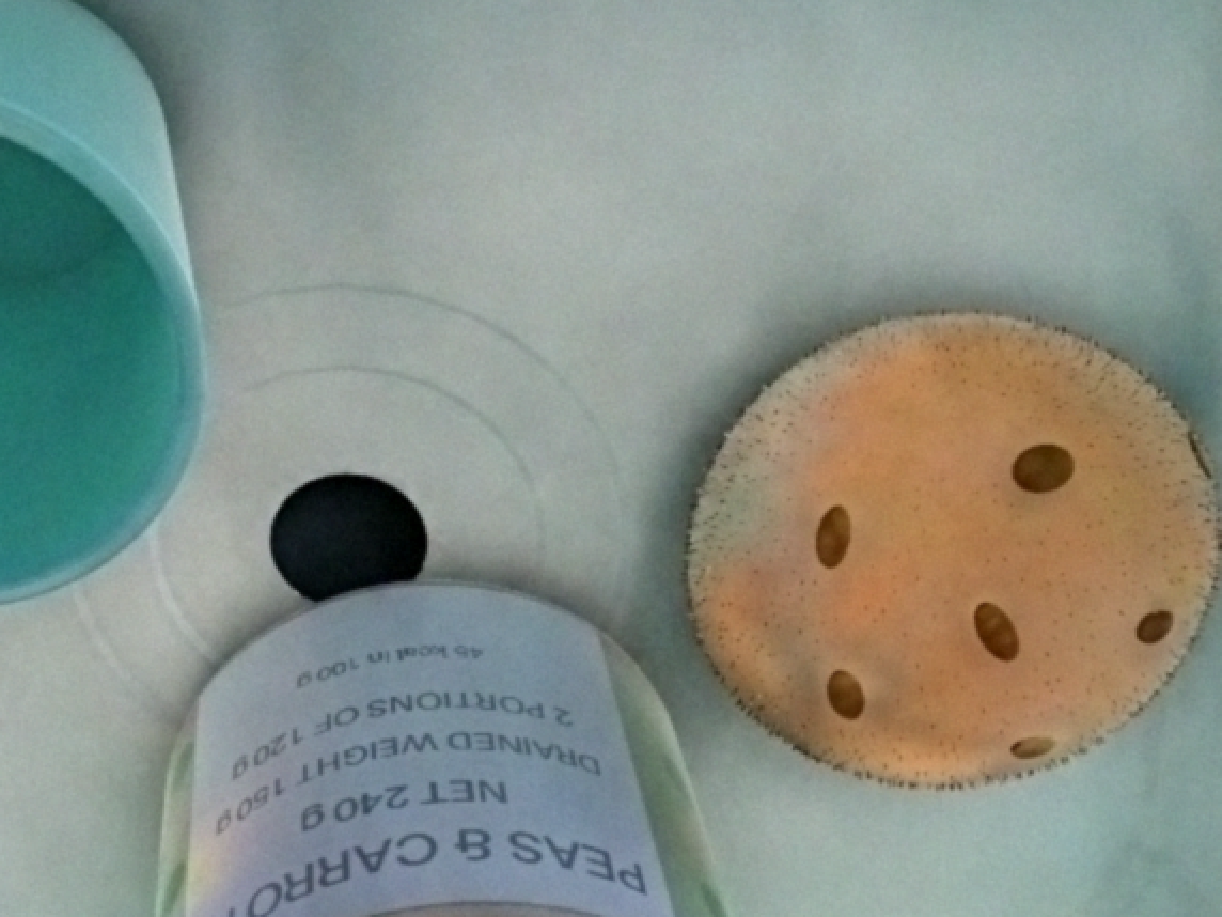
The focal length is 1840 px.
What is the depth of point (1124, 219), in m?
0.193
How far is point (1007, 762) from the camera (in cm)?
19.3
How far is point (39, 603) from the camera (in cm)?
21.1
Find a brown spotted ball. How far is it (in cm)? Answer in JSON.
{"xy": [936, 505], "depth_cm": 17.6}
